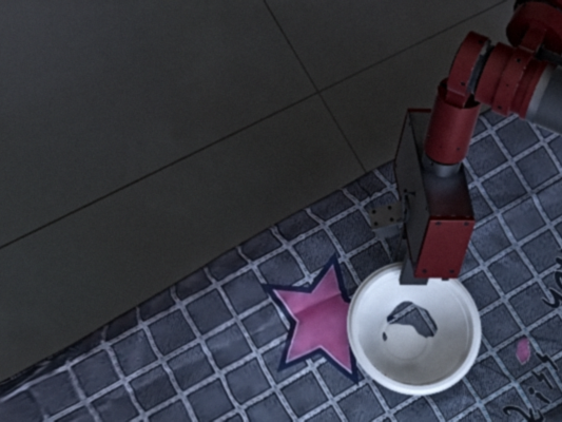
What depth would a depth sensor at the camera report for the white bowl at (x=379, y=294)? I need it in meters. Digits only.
1.84
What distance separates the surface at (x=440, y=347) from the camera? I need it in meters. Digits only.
1.85
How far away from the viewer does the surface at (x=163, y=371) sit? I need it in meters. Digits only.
1.80
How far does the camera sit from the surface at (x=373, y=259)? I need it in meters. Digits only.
1.86
